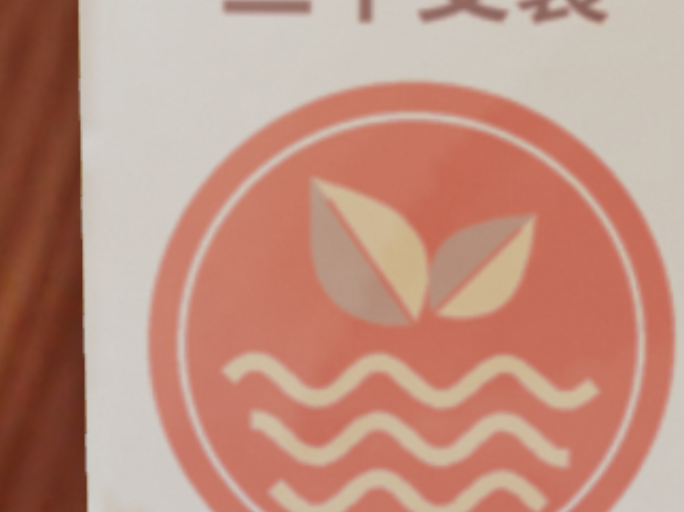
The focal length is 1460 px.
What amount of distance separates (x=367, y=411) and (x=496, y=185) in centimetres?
2.2

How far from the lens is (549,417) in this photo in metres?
0.122

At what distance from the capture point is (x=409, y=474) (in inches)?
4.85

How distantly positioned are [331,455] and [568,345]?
0.022 meters

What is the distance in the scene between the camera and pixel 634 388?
12.2 cm

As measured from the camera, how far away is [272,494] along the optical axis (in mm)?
124

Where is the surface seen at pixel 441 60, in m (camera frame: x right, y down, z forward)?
(0.008, -0.016, 0.119)

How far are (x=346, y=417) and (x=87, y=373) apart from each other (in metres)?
0.022

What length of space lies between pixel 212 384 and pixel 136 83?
2.6 centimetres

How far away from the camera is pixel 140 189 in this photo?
121 mm

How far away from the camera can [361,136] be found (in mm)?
120

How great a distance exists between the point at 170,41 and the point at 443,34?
0.073 feet

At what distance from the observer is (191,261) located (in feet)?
0.398

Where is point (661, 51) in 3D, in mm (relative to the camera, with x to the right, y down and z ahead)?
(26, -17, 119)

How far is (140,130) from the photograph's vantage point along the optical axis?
4.73 inches

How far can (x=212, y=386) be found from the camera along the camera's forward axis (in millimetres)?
123

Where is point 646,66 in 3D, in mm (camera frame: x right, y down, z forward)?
(25, -15, 119)
